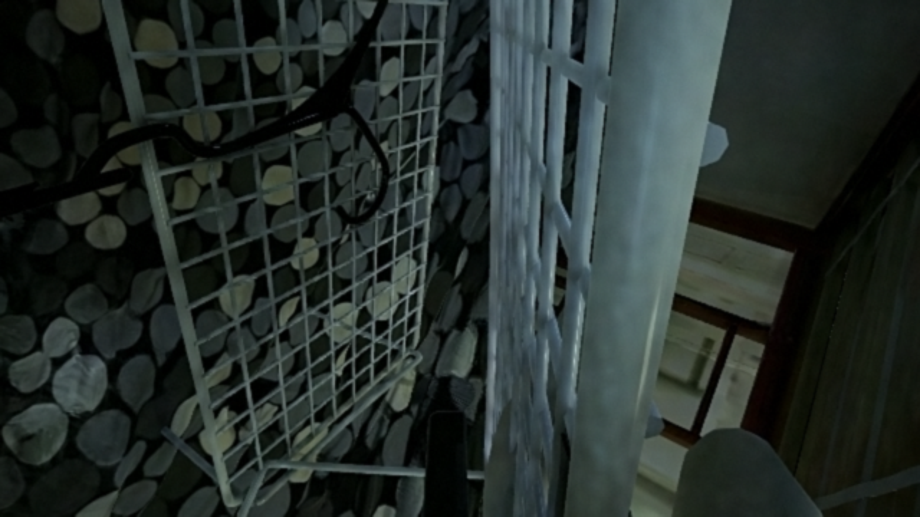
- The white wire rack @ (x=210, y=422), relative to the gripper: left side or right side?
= left
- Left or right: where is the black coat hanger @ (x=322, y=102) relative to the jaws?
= left
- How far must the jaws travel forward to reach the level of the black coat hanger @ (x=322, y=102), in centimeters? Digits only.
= 24.3
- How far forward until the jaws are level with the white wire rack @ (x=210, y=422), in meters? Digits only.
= 0.182
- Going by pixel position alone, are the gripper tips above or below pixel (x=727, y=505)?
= above
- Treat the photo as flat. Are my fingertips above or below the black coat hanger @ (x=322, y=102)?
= below
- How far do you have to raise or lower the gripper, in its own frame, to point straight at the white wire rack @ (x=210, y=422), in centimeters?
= down: 15.3
